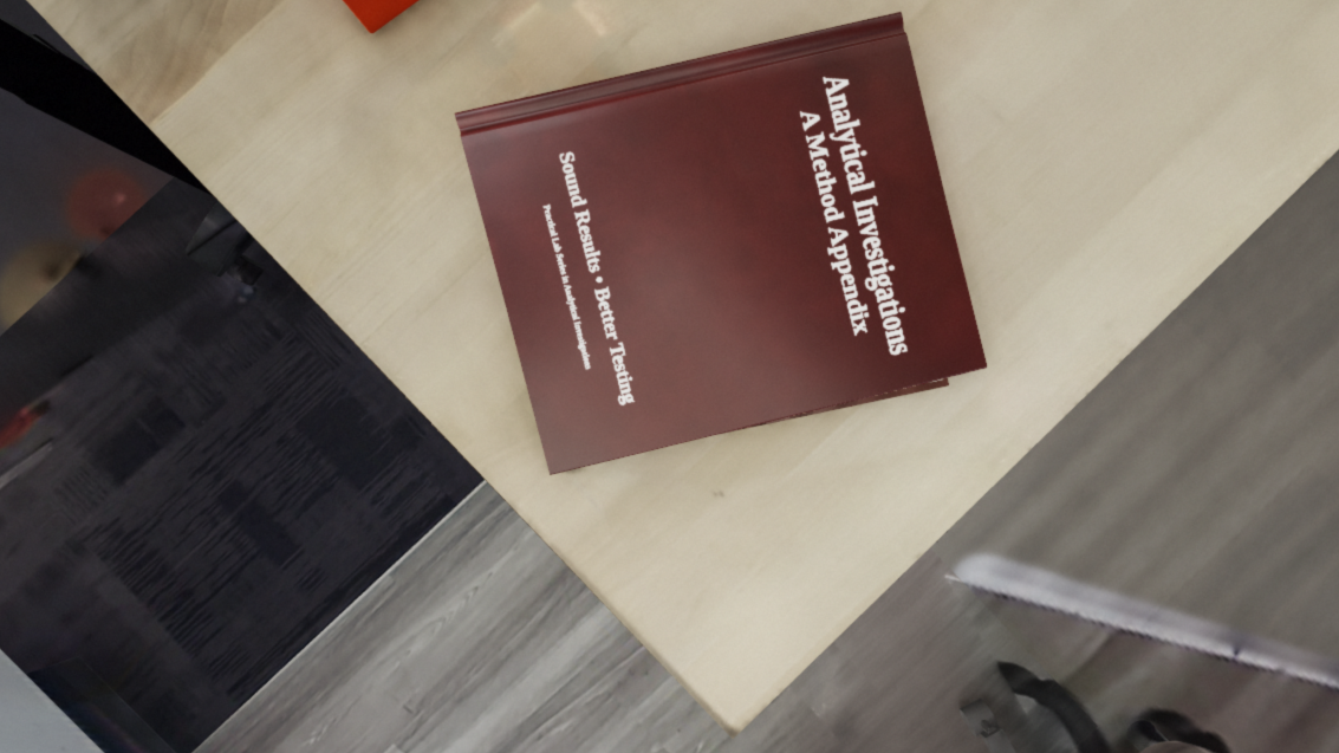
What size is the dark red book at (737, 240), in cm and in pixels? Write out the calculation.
Physical size ≈ 24.1 cm
Opposite edges: (502, 294), (945, 193)
Apparent size = sqrt((945 - 502)^2 + (294 - 193)^2) = 454 px
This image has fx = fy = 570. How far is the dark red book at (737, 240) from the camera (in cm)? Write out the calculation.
Distance = focal length * physical size / apparent size = 570 * 24.1 / 454 = 30.3 cm
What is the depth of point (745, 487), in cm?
33.8
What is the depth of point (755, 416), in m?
0.300
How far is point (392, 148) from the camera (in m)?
0.330
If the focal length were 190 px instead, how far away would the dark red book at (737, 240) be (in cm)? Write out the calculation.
Distance = focal length * physical size / apparent size = 190 * 24.1 / 454 = 10.1 cm
